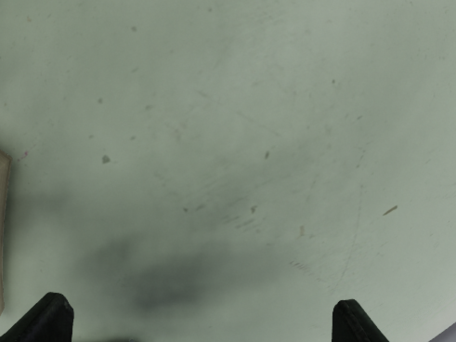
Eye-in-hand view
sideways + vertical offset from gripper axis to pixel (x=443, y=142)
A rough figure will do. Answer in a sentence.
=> To face pixel (x=443, y=142) head-on, the hand should translate 0.16m to the right and 0.05m up.
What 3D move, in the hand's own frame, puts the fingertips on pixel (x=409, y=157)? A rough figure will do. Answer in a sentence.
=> Relative to the gripper's fingertips, pixel (x=409, y=157) is positioned 0.13m to the right, 0.04m up and 0.09m forward.
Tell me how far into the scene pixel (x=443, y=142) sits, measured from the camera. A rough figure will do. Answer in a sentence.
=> Pixel (x=443, y=142) sits 0.15m from the camera.
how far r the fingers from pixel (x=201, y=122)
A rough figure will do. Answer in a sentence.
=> From the fingertips, the distance to pixel (x=201, y=122) comes to 0.09m.
